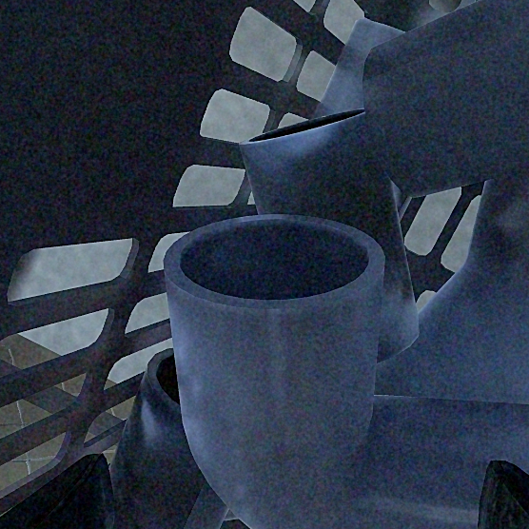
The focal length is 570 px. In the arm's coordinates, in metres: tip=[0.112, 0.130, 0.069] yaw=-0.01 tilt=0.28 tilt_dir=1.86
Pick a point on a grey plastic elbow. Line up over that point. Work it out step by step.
Grey plastic elbow: at (323, 503)
Going straight down, the gripper lands at: (299, 437)
Gap right in the image ≈ 0.005 m
Gap up in the image ≈ -0.019 m
Image right, in the arm's axes = (cos(yaw), sin(yaw)) = (cos(-0.01), sin(-0.01)) = (1.000, -0.010)
Image up, in the arm's axes = (-sin(yaw), cos(yaw)) = (0.010, 1.000)
Move = gap right × image right + gap up × image up = 0.005 × (1.000, -0.010) + (-0.019) × (0.010, 1.000) = (0.005, -0.019) m
New position = tip + move = (0.112, 0.130) + (0.005, -0.019) = (0.117, 0.111) m
Length of the move = √(0.005² + (-0.019)²) = 0.01965 m
Already lined up (within 0.02 m)? 0.01965 < 0.02, so yes
